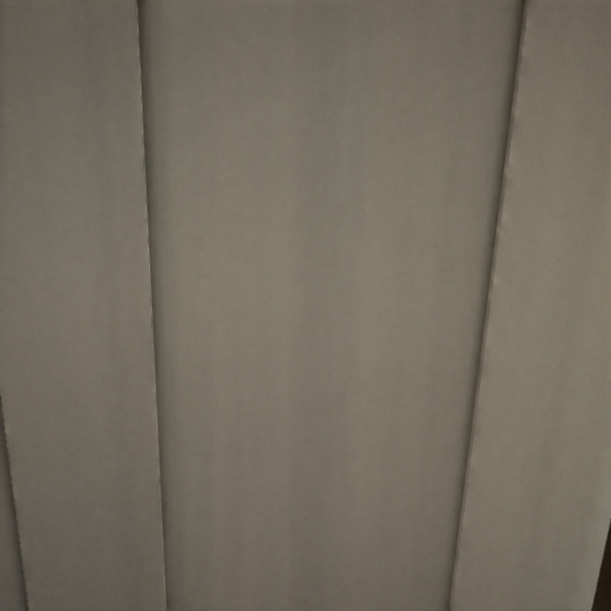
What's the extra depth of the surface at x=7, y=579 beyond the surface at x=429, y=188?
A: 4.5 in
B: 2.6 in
A
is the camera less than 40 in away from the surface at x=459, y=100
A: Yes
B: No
A
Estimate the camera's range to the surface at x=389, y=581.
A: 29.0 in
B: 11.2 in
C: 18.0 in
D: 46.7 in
A
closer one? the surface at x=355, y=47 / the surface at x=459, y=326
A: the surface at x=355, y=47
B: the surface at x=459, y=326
A
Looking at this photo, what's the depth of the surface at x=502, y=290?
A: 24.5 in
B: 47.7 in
A
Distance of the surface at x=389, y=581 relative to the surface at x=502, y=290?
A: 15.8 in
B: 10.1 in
B
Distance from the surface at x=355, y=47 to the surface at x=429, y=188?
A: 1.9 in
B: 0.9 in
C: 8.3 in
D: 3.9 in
D
